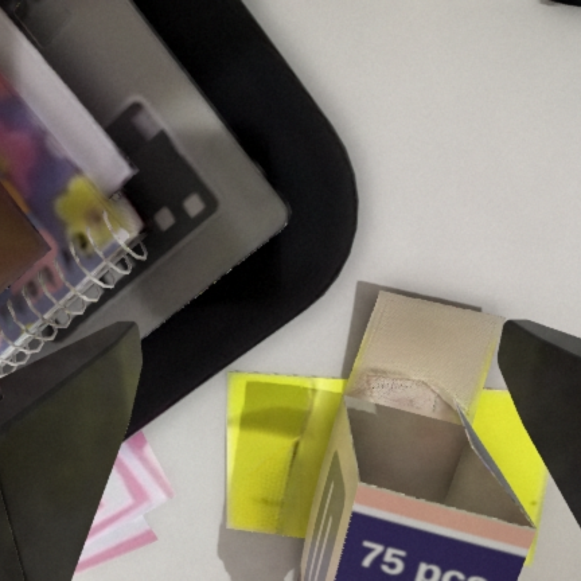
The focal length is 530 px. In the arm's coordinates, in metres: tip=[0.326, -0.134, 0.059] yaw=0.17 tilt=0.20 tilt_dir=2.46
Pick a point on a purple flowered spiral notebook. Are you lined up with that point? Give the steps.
Purple flowered spiral notebook: pixel (51, 136)
Spot straight below the gripper: (328, 263)
Error right in the picture: about -0.083 m
Error up in the picture: about 0.045 m
Picture right, in the arm's axes = (cos(yaw), sin(yaw)) = (cos(0.17), sin(0.17)) = (0.986, 0.169)
Picture up, in the arm's axes = (-sin(yaw), cos(yaw)) = (-0.169, 0.986)
Move = error right * picture right + error up * picture up = -0.083 * (0.986, 0.169) + 0.045 * (-0.169, 0.986) = (-0.089, 0.030) m
New position = tip + move = (0.326, -0.134) + (-0.089, 0.030) = (0.237, -0.104) m
Length of the move = sqrt((-0.089)^2 + 0.030^2) = 0.094 m
Lined up (within 0.02 m)? 0.094 >= 0.02, so no
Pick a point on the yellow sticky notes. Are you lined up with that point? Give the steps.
Yellow sticky notes: pixel (268, 420)
Spot straight below the gripper: (328, 263)
Error right in the picture: about -0.023 m
Error up in the picture: about -0.069 m
Picture right, in the arm's axes = (cos(yaw), sin(yaw)) = (cos(0.17), sin(0.17)) = (0.986, 0.169)
Picture up, in the arm's axes = (-sin(yaw), cos(yaw)) = (-0.169, 0.986)
Move = error right * picture right + error up * picture up = -0.023 * (0.986, 0.169) + (-0.069) * (-0.169, 0.986) = (-0.011, -0.072) m
New position = tip + move = (0.326, -0.134) + (-0.011, -0.072) = (0.315, -0.206) m
Length of the move = sqrt((-0.011)^2 + (-0.072)^2) = 0.073 m
Lined up (within 0.02 m)? 0.073 >= 0.02, so no
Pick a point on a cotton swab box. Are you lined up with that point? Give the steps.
Cotton swab box: pixel (408, 443)
Spot straight below the gripper: (328, 263)
Error right in the picture: about 0.033 m
Error up in the picture: about -0.074 m
Picture right, in the arm's axes = (cos(yaw), sin(yaw)) = (cos(0.17), sin(0.17)) = (0.986, 0.169)
Picture up, in the arm's axes = (-sin(yaw), cos(yaw)) = (-0.169, 0.986)
Move = error right * picture right + error up * picture up = 0.033 * (0.986, 0.169) + (-0.074) * (-0.169, 0.986) = (0.045, -0.067) m
New position = tip + move = (0.326, -0.134) + (0.045, -0.067) = (0.371, -0.201) m
Length of the move = sqrt(0.045^2 + (-0.067)^2) = 0.081 m
Lined up (within 0.02 m)? 0.081 >= 0.02, so no
